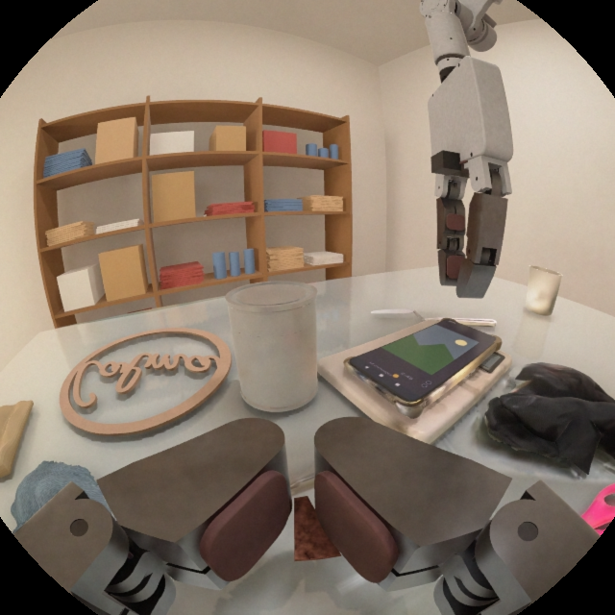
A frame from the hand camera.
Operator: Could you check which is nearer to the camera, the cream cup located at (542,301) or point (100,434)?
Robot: point (100,434)
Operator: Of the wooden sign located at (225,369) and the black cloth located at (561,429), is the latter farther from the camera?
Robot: no
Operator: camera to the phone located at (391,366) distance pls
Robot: 0.193m
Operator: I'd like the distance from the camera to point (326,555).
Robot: 0.050m
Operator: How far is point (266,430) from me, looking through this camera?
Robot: 0.067m
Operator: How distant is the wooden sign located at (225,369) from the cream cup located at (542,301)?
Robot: 0.498m
